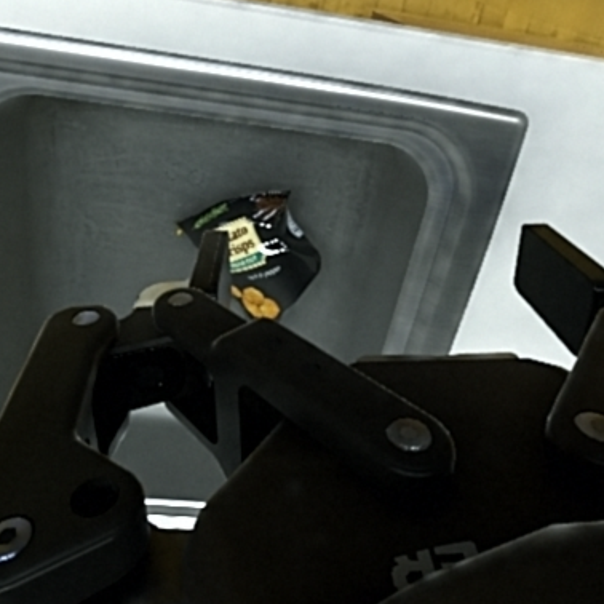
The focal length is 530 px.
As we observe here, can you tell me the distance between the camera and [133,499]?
0.072 m

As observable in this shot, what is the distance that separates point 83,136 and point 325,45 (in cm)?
26.6

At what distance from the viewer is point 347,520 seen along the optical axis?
0.237 ft

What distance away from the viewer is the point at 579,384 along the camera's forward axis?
84mm

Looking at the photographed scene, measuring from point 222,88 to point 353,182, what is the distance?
21.8 centimetres

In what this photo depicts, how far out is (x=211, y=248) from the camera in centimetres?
14.0

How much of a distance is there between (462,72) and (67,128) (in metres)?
0.354

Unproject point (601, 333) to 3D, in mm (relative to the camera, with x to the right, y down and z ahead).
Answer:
(50, 4, 96)

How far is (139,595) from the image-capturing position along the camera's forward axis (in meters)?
0.071

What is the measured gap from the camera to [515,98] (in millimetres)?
372

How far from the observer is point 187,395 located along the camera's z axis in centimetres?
11.9

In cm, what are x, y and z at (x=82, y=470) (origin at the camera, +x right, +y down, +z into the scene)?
(-2.9, 2.1, 7.5)

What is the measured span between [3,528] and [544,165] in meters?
0.425

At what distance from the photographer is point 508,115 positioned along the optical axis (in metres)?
0.375

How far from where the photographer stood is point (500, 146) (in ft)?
1.271

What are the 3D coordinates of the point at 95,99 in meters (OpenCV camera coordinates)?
(-0.146, -0.144, 0.349)
